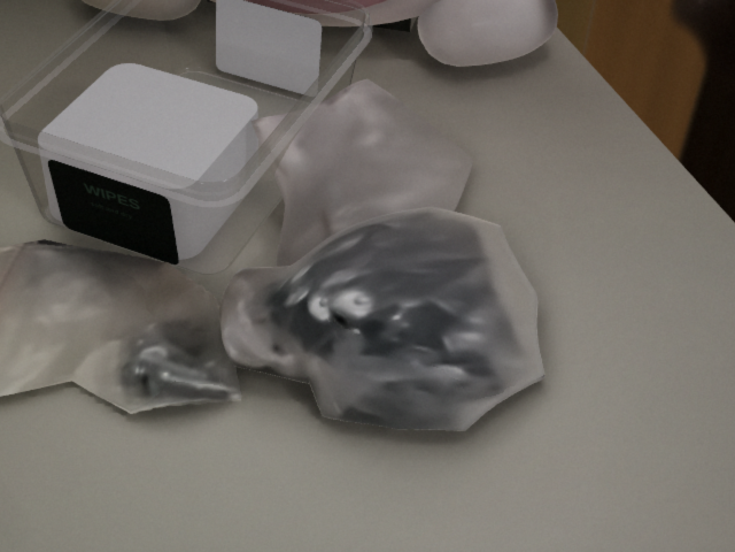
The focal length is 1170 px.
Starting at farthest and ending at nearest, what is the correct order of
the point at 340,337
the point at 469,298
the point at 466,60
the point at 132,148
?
the point at 466,60, the point at 132,148, the point at 469,298, the point at 340,337

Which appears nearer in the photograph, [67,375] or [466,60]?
[67,375]

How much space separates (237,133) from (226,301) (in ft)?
0.278

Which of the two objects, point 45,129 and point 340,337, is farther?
point 45,129

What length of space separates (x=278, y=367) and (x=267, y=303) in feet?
0.088

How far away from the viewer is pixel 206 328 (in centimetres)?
47.9

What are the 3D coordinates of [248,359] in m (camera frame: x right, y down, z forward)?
(-0.046, 0.032, 0.448)

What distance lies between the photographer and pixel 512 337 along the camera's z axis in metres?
0.469

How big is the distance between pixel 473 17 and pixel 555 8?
5.1 cm

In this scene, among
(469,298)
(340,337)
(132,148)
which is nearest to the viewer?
(340,337)

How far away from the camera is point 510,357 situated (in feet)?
1.515

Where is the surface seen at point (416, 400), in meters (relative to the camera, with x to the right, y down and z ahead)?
(0.018, 0.047, 0.437)

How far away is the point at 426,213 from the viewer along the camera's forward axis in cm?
51.4

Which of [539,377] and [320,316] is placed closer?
[320,316]

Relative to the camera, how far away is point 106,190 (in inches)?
19.26

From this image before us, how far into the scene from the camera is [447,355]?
0.441m

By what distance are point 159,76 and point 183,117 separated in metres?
0.035

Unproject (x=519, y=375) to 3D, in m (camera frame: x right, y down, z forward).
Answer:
(0.060, 0.039, 0.460)

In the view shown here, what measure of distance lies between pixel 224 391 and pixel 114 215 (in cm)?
9.8

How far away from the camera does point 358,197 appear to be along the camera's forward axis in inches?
20.22

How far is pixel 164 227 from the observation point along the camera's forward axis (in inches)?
19.32

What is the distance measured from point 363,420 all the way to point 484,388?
4.8 centimetres

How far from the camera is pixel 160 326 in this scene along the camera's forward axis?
0.475 meters
